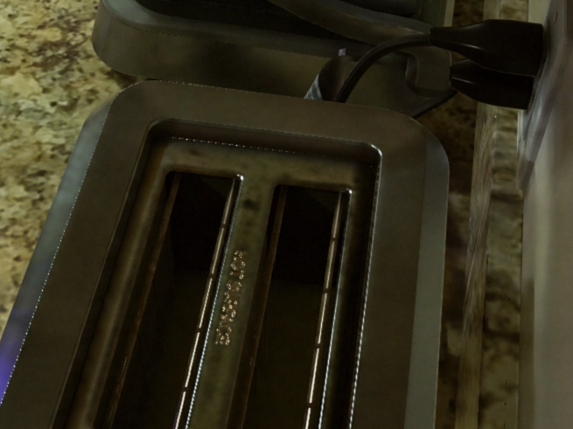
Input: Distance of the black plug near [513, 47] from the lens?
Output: The black plug near [513, 47] sits about 540 mm away.
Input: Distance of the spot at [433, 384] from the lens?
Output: The spot at [433, 384] sits about 420 mm away.
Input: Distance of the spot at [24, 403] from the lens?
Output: The spot at [24, 403] sits about 401 mm away.
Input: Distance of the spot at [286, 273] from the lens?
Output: The spot at [286, 273] sits about 567 mm away.
